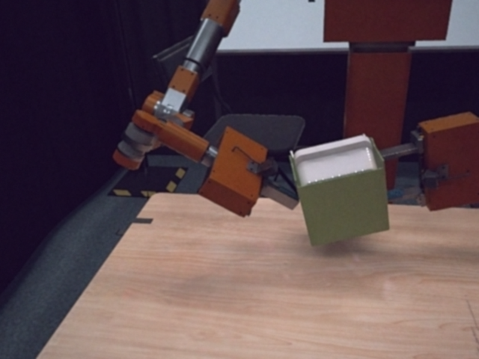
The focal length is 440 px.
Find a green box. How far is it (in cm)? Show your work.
Position in the image: (346, 210)
Opposite edges: (332, 142), (354, 236)
Span in the image = √((354 - 332)² + (236 - 142)²) = 97 px
True span ≈ 17.0 cm
Depth = focal length · true span / span in the image = 440 · 17.0 / 97 = 77.1 cm
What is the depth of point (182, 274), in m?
0.809
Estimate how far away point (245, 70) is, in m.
2.389
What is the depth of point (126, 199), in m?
2.304
